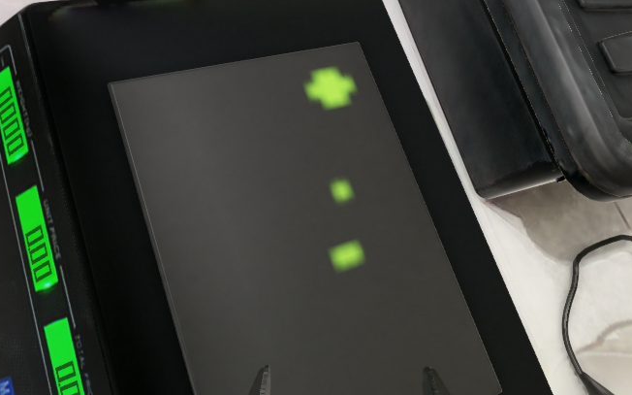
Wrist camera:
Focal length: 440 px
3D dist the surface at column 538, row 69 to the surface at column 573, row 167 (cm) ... 6
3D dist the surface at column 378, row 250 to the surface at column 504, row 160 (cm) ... 15
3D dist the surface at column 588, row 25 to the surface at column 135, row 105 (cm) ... 29
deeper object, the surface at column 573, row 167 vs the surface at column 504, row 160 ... surface at column 504, row 160
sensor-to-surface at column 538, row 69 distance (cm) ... 27
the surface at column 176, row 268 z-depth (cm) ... 23
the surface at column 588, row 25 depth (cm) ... 29
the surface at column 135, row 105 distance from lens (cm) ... 24
